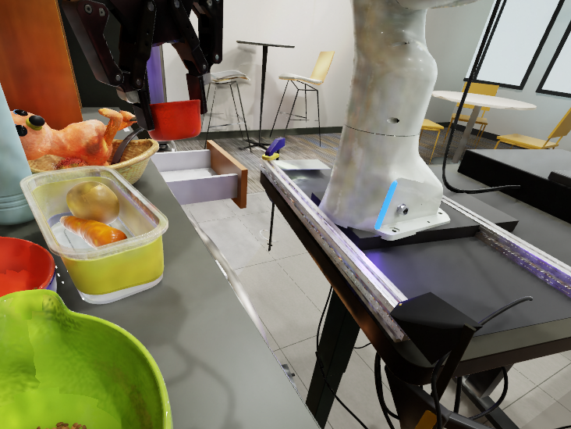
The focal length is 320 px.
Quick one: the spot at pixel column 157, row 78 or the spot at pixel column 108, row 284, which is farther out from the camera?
Probably the spot at pixel column 157, row 78.
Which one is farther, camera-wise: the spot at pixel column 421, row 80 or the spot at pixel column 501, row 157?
The farther one is the spot at pixel column 501, row 157.
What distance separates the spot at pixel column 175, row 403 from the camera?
23.3cm.
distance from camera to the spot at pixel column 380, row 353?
About 34.3cm.
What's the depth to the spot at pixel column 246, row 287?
The spot at pixel column 246, row 287 sits about 166.3cm away.
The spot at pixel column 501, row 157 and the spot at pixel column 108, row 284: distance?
The distance is about 91.3cm.
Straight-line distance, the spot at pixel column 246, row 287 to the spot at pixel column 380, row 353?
It's about 138.4cm.
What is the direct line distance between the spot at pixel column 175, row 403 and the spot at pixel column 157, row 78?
Close to 124.3cm.
